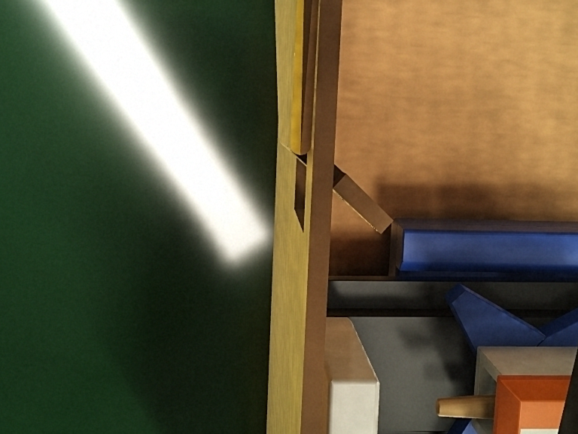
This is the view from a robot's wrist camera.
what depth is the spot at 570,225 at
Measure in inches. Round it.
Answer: Roughly 7 inches.
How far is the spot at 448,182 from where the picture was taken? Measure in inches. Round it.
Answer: It's about 7 inches away.
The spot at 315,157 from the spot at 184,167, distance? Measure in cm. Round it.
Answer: About 10 centimeters, straight-line.
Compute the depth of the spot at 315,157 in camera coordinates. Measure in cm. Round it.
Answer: Estimated at 9 centimeters.
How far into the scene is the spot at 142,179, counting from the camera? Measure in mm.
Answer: Approximately 187 millimeters.
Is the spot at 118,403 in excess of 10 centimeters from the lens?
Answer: Yes
